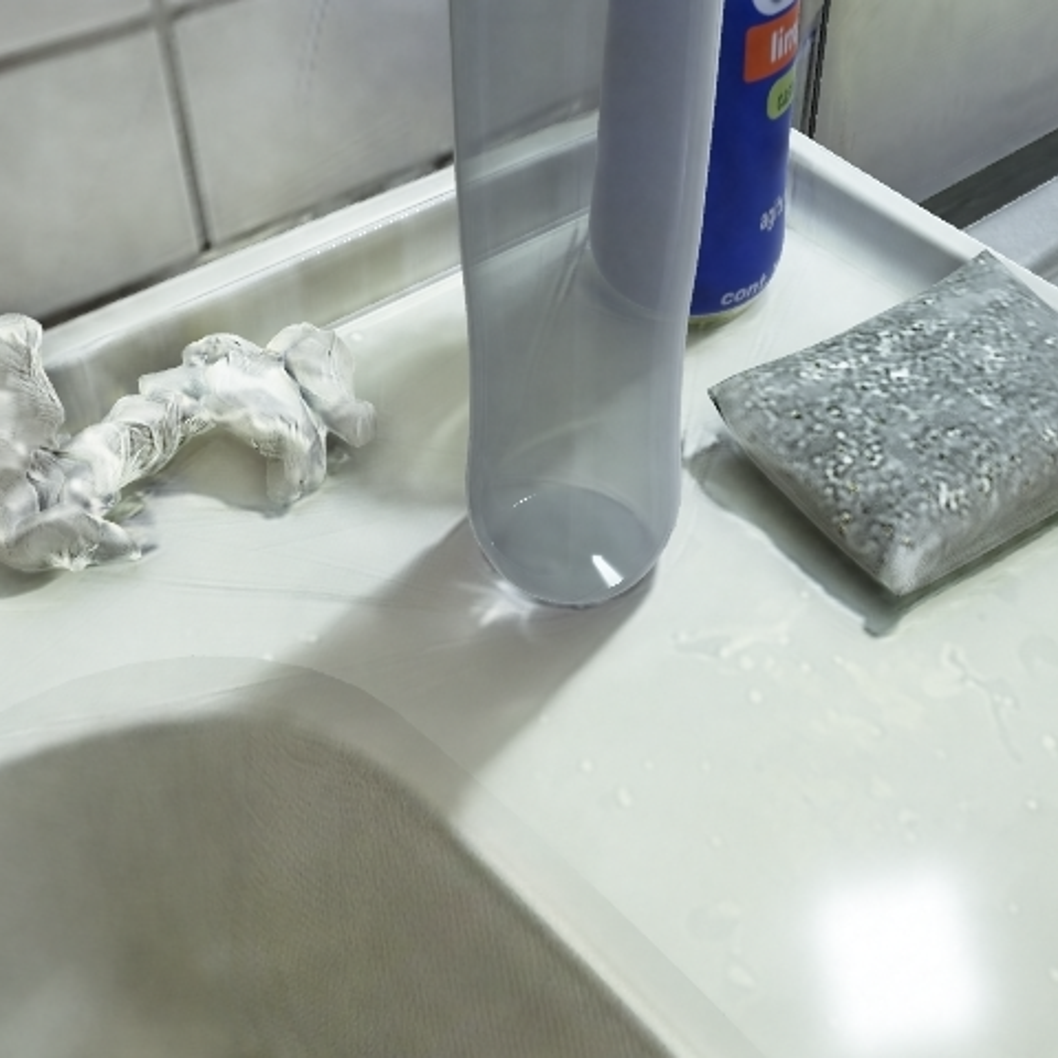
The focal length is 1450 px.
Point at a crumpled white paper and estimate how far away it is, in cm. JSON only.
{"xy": [5, 384], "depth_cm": 39.0}
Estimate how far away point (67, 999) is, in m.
0.390
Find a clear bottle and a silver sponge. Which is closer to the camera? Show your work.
Clear bottle: pixel (611, 144), depth ≈ 29.5 cm
Silver sponge: pixel (970, 362), depth ≈ 43.3 cm
Depths: 29.5 < 43.3
Closer to the camera: clear bottle
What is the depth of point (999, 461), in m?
0.408
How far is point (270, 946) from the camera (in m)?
0.402
